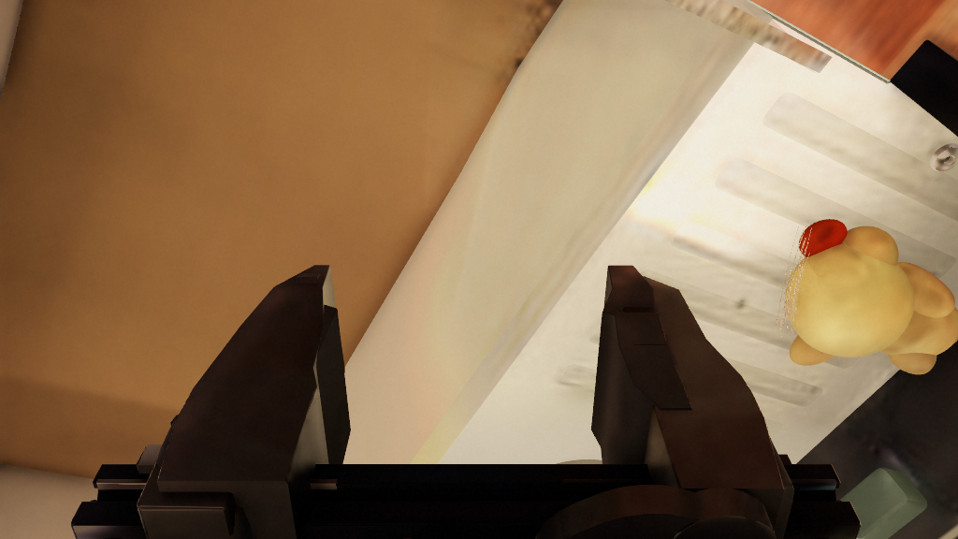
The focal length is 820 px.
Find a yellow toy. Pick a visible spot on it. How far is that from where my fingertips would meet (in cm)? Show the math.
Where the fingertips would meet: pixel (468, 331), depth ≈ 14.4 cm
Yellow toy: pixel (872, 289), depth ≈ 19.5 cm
Forward = object depth - fingertip depth = 19.5 - 14.4 = 5.1 cm
Right of the fingertips ≈ 9.5 cm
Down from the fingertips ≈ -0.6 cm
Distance = sqrt(forward^2 + right^2 + down^2) = sqrt(5.1^2 + 9.5^2 + (-0.6)^2) = 10.8 cm
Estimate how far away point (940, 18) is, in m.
0.177
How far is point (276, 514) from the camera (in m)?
0.097
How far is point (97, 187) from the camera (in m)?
0.278
